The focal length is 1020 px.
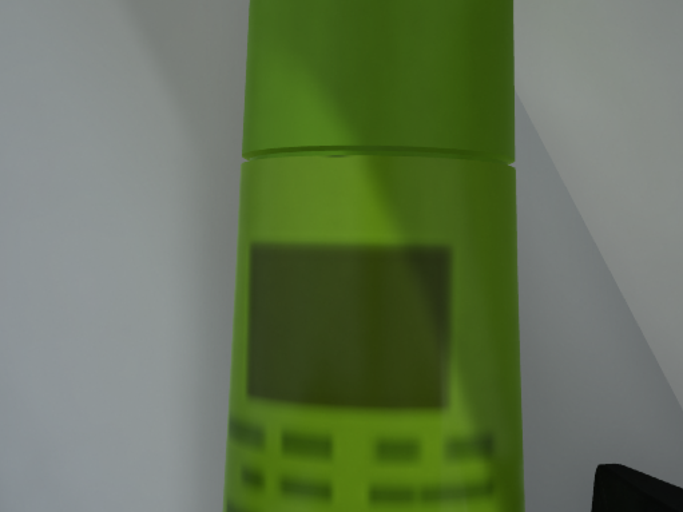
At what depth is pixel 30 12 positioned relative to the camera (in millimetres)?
124

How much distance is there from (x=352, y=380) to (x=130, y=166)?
0.146 feet

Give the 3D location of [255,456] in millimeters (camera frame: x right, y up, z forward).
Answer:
(-8, -20, 101)

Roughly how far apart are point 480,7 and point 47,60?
55mm

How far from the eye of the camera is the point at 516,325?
0.104 m

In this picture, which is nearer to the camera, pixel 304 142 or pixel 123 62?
pixel 304 142

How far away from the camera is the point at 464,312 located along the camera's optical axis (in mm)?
97

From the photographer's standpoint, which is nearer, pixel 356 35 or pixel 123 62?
pixel 356 35

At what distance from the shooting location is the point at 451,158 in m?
0.097

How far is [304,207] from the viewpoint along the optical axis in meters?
0.097

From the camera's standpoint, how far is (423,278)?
95 mm

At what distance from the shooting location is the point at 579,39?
0.105m

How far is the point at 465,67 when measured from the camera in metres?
0.097

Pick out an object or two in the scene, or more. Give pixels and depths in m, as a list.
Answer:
- large bright green tube (385, 382): 0.095 m

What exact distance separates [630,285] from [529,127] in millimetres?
22

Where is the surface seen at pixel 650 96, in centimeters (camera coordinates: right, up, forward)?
(3.0, 1.5, 9.8)

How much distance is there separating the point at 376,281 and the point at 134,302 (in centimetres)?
4.0
